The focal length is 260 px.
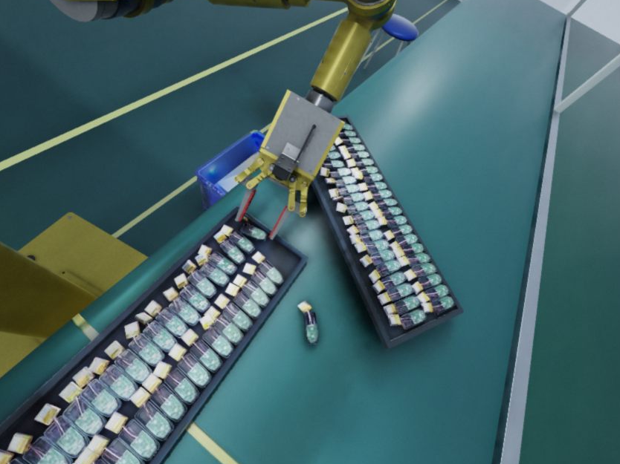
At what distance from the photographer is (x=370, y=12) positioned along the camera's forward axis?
29.5 centimetres

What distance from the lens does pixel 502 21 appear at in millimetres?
1434

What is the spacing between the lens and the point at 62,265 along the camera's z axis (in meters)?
0.867

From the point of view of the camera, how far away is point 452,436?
0.421m

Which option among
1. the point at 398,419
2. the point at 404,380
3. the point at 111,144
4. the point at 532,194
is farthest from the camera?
the point at 111,144

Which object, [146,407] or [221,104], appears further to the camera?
[221,104]

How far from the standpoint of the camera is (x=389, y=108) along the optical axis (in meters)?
0.772

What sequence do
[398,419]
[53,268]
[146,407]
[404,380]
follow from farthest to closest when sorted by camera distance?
[53,268] → [404,380] → [398,419] → [146,407]

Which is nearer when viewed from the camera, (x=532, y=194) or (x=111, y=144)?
(x=532, y=194)

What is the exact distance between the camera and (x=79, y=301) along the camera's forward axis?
75.2cm

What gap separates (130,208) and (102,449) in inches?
48.26

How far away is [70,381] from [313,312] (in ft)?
1.050

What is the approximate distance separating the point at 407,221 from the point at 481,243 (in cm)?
23.6

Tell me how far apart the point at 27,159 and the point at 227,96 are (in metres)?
1.128

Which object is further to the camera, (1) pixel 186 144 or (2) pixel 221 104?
(2) pixel 221 104

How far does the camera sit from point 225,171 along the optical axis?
1.309 metres

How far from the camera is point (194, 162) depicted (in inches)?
58.68

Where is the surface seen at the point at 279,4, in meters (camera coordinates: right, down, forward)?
(-0.038, -0.282, 0.309)

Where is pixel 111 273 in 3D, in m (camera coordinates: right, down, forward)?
(-0.666, 0.135, 0.892)

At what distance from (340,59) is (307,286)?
34.9 centimetres

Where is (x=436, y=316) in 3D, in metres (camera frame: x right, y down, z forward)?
(0.212, 0.139, 0.452)

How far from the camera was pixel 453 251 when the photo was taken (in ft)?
1.917

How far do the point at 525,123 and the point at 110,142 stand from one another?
1929 mm
